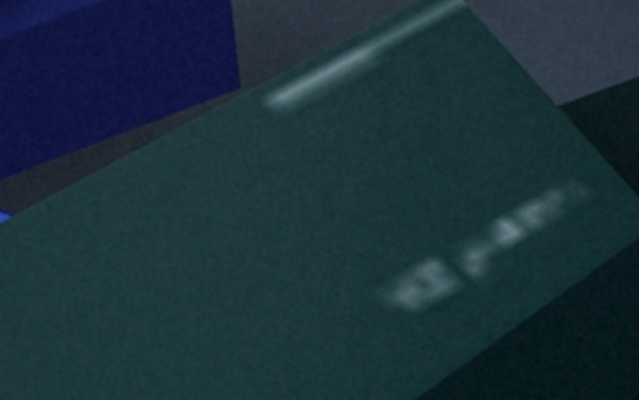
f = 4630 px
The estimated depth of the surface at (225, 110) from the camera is 0.593 metres.
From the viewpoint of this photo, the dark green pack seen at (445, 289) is 0.567 metres away.
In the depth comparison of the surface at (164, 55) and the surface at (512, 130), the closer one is the surface at (512, 130).
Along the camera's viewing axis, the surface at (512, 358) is 0.564 metres out.
